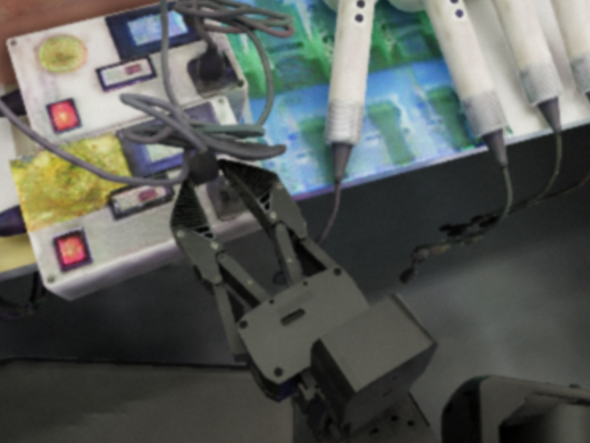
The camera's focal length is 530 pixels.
is point [7, 19] behind point [5, 361] depth-wise
Options: No | Yes
No

I'm trying to figure out how much farther back point [514, 338] is than point [408, 107]. Any idea?
Options: 145.1 centimeters | 82.2 centimeters | 26.4 centimeters | 46.6 centimeters
82.2 centimeters

Along the viewing direction, how far away is point [443, 165]?
Options: 156.1 centimeters | 87.0 centimeters
156.1 centimeters

